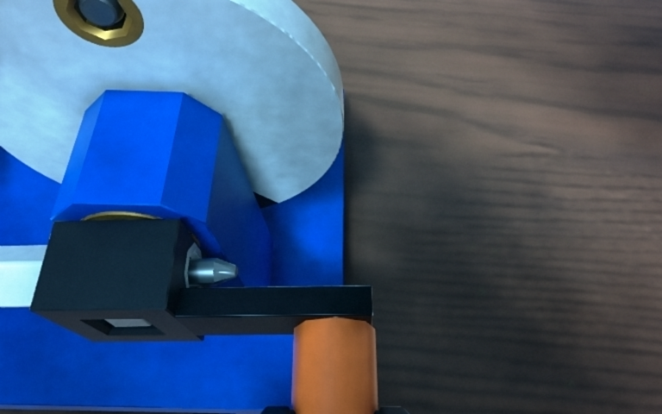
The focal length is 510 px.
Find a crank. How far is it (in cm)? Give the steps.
Position in the image: (333, 341)
Endpoints: (46, 249), (376, 365)
Size in the image = sqrt((376 - 46)^2 + (365 - 249)^2) = 350 px
True size ≈ 6.2 cm
Distance from the camera = focal length * true size / size in the image = 510 * 6.2 / 350 = 9.0 cm
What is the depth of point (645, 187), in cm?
19.7
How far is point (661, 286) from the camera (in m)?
0.18
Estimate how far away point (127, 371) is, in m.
0.15
